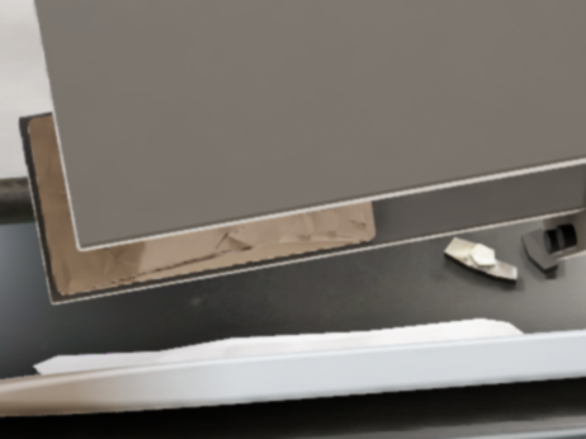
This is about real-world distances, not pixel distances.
direct distance point column 286, row 414–point column 500, row 53 = 20.1cm.
foreground pick, point column 168, row 61 vs point column 169, row 297 = Point column 168, row 61.
further back: point column 449, row 169 or point column 231, row 316 = Point column 231, row 316.
